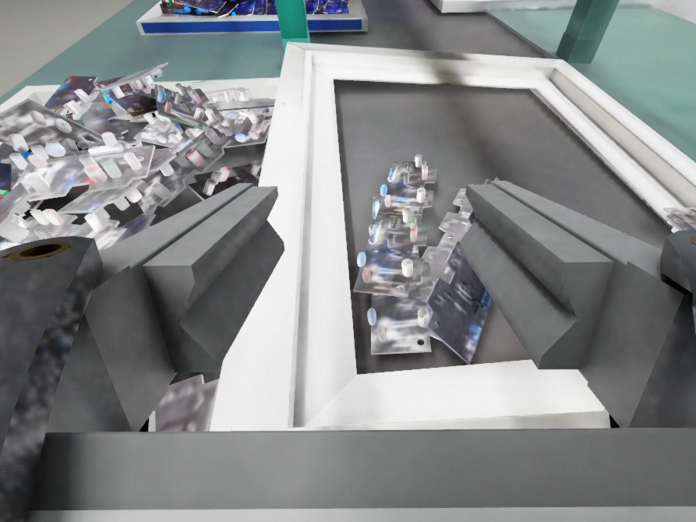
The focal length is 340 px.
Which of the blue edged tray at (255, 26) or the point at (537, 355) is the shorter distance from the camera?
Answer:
The point at (537, 355).
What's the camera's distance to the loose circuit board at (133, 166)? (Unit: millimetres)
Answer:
About 218 mm.
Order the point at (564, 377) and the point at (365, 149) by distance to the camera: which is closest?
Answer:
The point at (564, 377).
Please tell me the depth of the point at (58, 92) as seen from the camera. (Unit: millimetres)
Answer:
About 374 mm.
